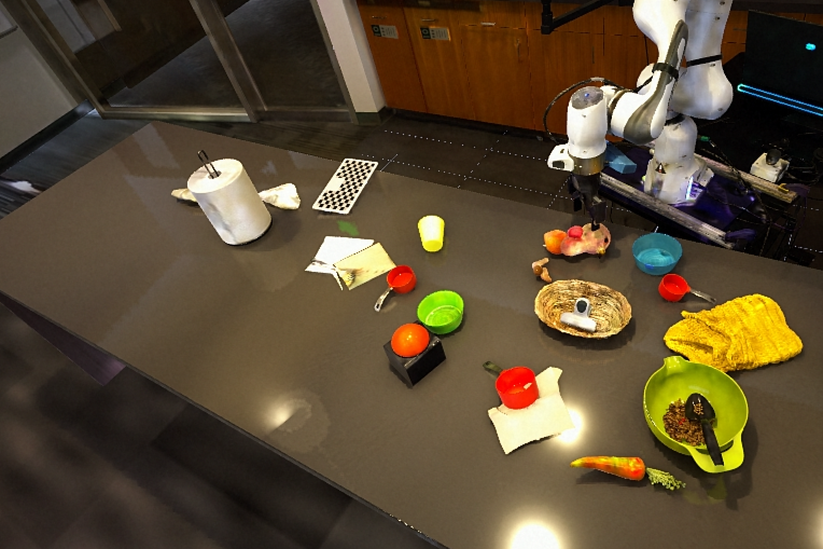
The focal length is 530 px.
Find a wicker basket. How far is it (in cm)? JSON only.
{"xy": [617, 326], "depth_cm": 124.4}
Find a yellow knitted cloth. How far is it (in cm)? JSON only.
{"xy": [735, 339], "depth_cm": 115.0}
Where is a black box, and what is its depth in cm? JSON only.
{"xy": [407, 344], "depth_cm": 120.3}
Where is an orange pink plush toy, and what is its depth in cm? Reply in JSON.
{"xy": [558, 238], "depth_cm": 141.7}
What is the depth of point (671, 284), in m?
1.329
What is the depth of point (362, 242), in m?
1.636
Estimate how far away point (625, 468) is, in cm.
100.5
